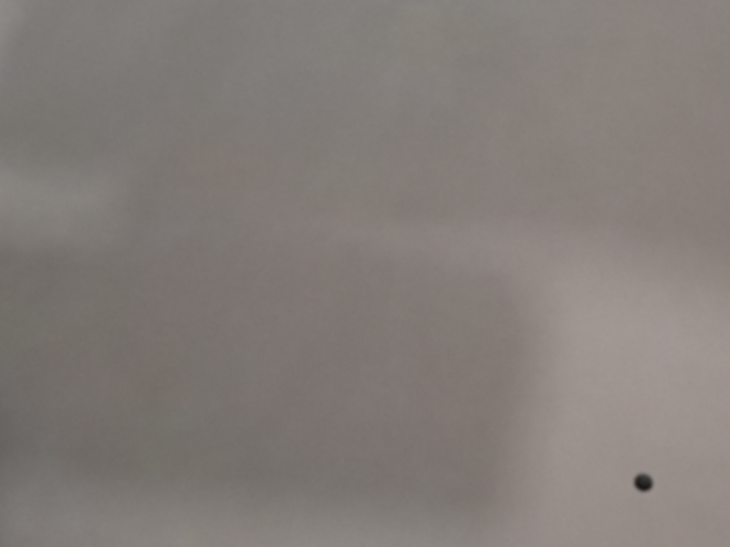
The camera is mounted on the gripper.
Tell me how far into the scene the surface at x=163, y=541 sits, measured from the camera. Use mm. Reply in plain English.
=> I'd say 264 mm.
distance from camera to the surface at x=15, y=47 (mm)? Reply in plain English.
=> The camera is 301 mm from the surface at x=15, y=47.
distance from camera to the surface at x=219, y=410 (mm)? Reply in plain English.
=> Its depth is about 273 mm.
